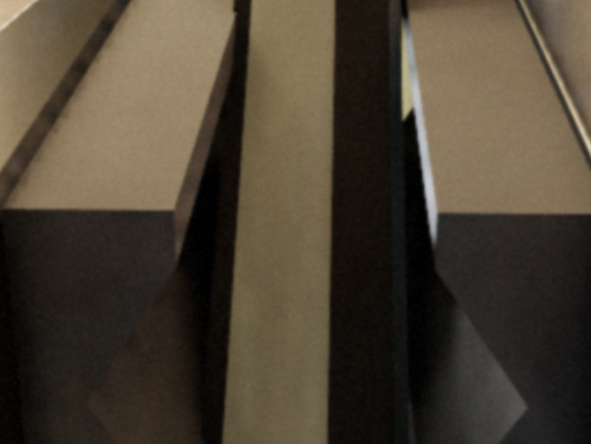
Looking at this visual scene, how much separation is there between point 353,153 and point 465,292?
26mm

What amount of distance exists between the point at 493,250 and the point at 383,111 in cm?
2.9

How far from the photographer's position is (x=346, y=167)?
8.7 centimetres

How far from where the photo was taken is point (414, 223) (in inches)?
3.99

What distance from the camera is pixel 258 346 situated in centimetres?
7.9

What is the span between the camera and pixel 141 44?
0.289ft

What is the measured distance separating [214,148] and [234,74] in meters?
0.017

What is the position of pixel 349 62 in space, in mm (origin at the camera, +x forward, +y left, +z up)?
(93, -4, 10)

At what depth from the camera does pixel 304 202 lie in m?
0.085

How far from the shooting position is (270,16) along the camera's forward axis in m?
0.095

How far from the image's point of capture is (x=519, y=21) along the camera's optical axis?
3.67 inches

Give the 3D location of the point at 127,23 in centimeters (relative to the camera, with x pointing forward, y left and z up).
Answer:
(9.3, 1.1, 1.3)

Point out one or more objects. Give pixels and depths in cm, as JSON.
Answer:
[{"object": "long board", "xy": [321, 311], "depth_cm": 8.1}]

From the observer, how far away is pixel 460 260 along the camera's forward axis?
2.46 inches
